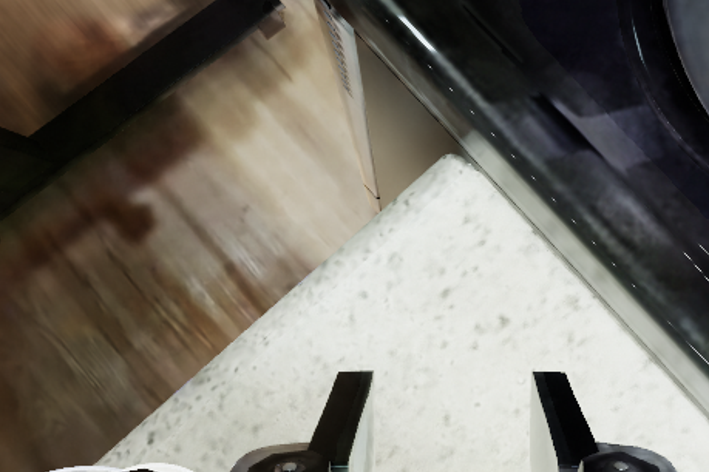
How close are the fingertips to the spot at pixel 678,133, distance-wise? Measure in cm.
The fingertips are 16.1 cm from the spot at pixel 678,133.

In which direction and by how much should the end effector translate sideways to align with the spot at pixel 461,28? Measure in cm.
Best guess: 0.4 cm right.

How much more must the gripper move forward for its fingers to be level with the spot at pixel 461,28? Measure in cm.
The spot at pixel 461,28: 11.9 cm.

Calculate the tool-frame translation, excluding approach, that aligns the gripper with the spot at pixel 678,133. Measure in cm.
To line the gripper up with the spot at pixel 678,133 in its own frame, it should move 8.8 cm right and 5.6 cm up.

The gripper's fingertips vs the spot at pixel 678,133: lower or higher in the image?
The gripper's fingertips are lower in the image.

